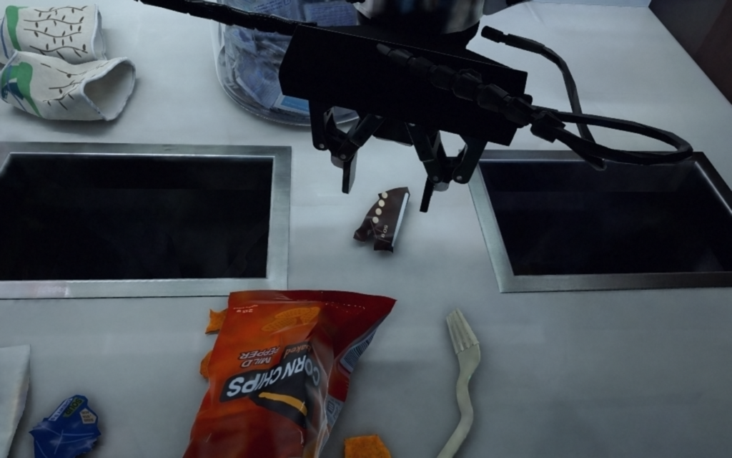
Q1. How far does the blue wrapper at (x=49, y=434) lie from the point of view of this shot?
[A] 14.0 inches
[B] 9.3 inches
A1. A

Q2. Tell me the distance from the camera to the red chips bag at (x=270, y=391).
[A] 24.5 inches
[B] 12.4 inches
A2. B

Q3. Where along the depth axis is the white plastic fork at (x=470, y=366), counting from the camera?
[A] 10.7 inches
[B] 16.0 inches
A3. B

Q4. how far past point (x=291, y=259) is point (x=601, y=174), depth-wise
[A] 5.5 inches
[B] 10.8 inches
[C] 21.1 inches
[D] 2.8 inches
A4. A

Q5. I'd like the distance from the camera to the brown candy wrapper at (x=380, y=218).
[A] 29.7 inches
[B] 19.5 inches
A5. B

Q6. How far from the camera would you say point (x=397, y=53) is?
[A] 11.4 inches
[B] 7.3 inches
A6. A

